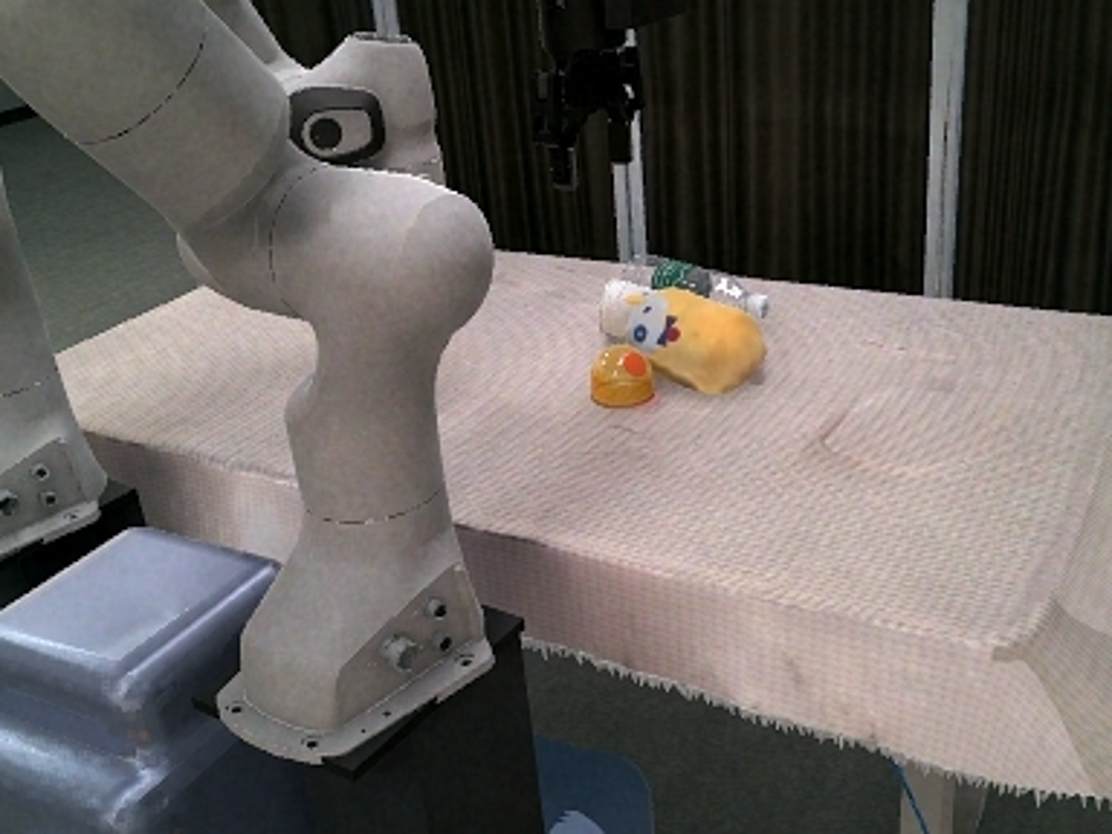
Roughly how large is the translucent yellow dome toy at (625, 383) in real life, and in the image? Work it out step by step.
Actual size ≈ 7.0 cm
Opposite edges: (625, 345), (625, 408)
Size in the image = 408 - 345 = 63 px
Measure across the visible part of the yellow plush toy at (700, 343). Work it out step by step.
Actual size ≈ 16.0 cm
Opposite edges: (629, 318), (759, 364)
Size in the image = sqrt((759 - 629)^2 + (364 - 318)^2) = 138 px
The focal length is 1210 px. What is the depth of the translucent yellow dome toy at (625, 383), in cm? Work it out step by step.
Depth = focal length * actual size / size in the image = 1210 * 7.0 / 63 = 134.4 cm
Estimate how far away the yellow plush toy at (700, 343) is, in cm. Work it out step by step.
Depth = focal length * actual size / size in the image = 1210 * 16.0 / 138 = 140.3 cm
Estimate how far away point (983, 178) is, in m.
1.817
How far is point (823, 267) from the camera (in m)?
2.011
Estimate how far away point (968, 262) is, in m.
1.896
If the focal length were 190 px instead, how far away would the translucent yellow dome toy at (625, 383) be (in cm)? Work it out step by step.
Depth = focal length * actual size / size in the image = 190 * 7.0 / 63 = 21.1 cm
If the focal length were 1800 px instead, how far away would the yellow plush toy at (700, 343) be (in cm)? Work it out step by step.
Depth = focal length * actual size / size in the image = 1800 * 16.0 / 138 = 208.7 cm
